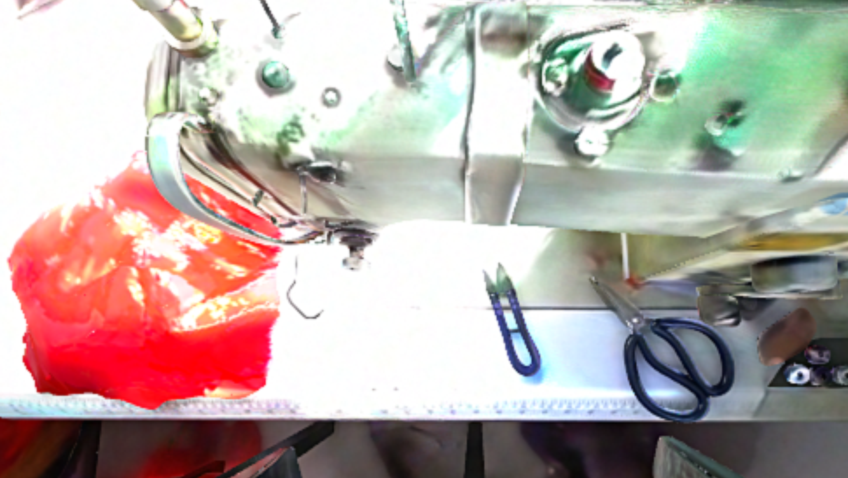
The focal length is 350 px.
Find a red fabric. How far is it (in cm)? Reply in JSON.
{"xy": [100, 295], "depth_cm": 36.8}
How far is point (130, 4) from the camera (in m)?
0.420
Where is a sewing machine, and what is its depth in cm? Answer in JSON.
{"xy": [771, 142], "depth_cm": 16.2}
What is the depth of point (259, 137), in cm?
16.4
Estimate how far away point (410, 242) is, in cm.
39.8
